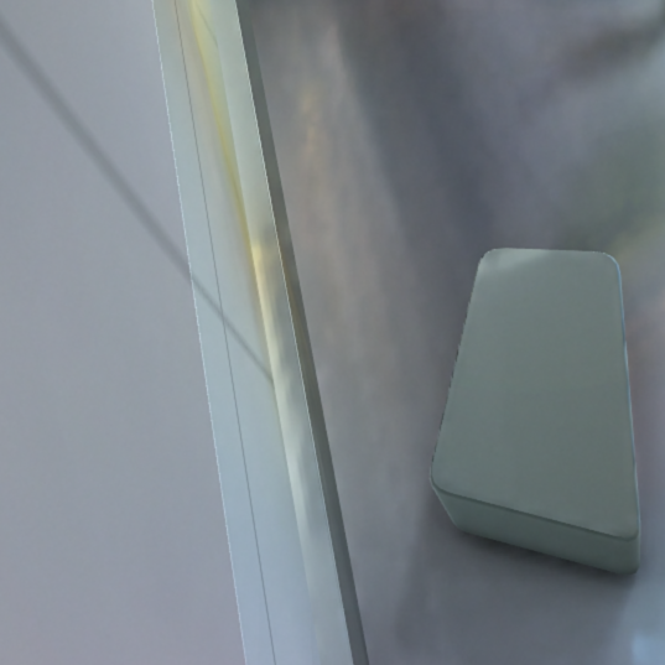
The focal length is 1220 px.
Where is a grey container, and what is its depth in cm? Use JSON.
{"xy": [562, 332], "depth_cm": 51.4}
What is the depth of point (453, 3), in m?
0.674
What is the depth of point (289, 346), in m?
0.576
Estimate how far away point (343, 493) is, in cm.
58.5
